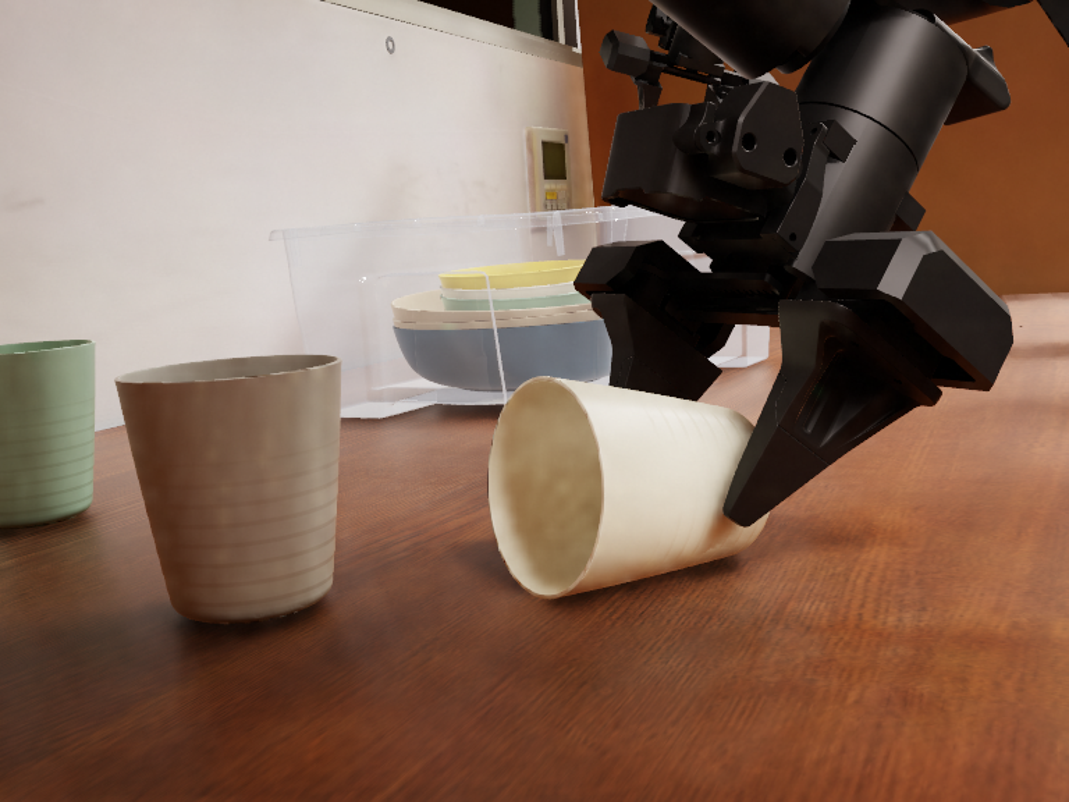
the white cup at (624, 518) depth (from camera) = 38.8 centimetres
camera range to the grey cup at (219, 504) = 38.8 centimetres
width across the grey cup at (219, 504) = 6.4 centimetres
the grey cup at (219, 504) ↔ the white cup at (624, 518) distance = 13.0 centimetres
